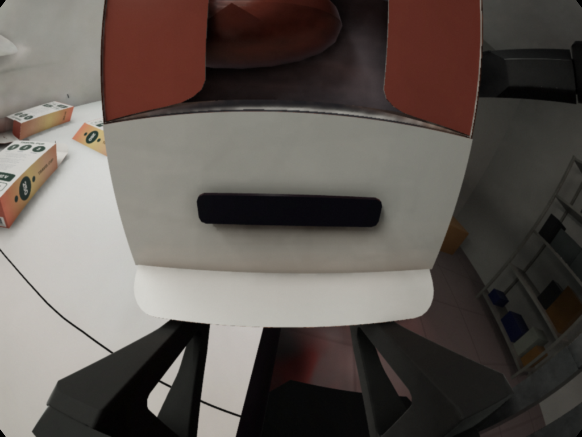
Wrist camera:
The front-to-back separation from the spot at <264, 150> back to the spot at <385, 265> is 2 cm.
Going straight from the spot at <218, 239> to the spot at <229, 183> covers 2 cm.
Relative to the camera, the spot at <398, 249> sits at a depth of 8 cm.
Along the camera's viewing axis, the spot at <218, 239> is 8 cm out.
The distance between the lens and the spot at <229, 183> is 7 cm.
